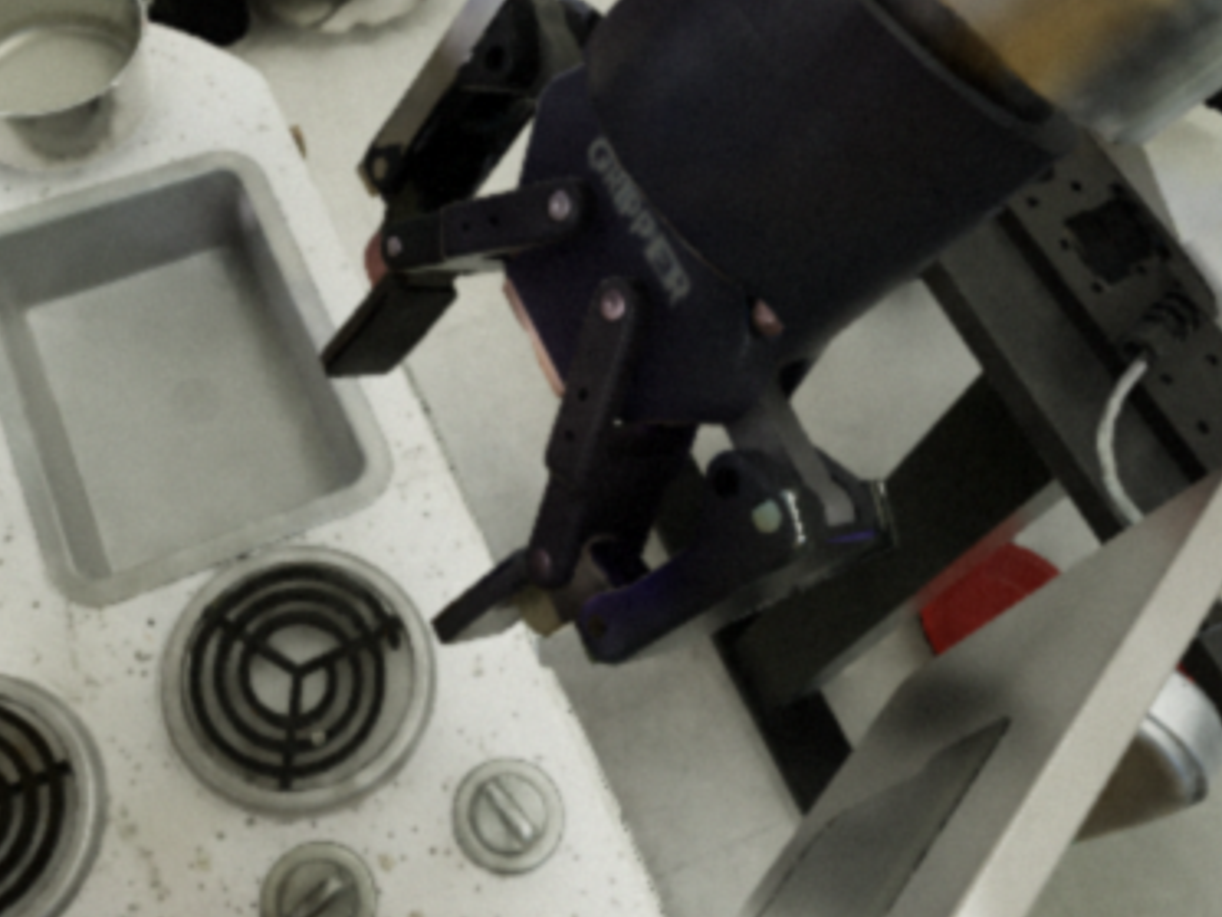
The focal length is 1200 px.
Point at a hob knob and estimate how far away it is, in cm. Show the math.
Location: (520, 826)
Opposite edges: (509, 776), (509, 857)
Apparent size = 857 - 776 = 81 px
Physical size ≈ 3.6 cm
Depth = focal length · physical size / apparent size = 1200 · 3.6 / 81 = 53.3 cm
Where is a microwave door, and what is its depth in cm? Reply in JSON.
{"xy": [970, 790], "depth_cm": 21.0}
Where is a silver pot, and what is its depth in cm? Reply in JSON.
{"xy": [70, 14], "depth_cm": 75.6}
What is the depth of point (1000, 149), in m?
0.182
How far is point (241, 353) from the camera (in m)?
0.746
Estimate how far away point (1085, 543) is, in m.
1.275
